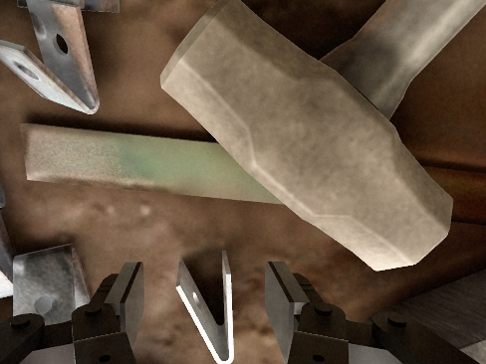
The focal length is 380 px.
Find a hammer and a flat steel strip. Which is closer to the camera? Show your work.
Hammer: at (332, 146), depth: about 12.6 cm
Flat steel strip: at (158, 174), depth: about 17.7 cm
Compare the depths: 12.6 < 17.7
Closer to the camera: hammer
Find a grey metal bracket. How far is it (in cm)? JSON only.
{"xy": [210, 329], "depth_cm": 17.4}
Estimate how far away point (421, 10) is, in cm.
12.5
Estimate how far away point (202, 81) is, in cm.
12.5
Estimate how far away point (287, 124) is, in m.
0.125
